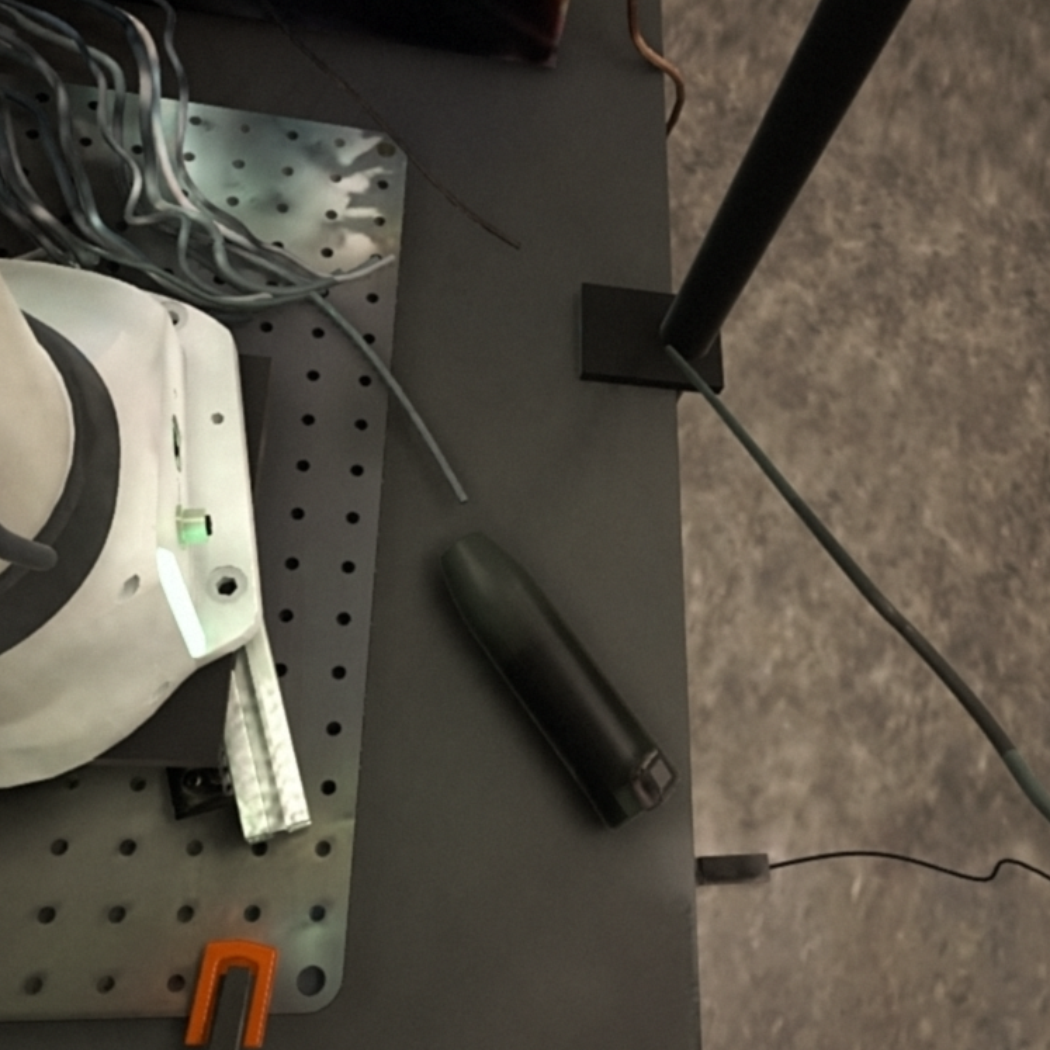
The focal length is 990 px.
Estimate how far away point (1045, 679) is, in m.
1.475
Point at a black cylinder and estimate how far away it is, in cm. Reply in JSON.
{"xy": [609, 761], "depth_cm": 43.1}
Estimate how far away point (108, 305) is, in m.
0.370
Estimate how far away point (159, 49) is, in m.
0.571
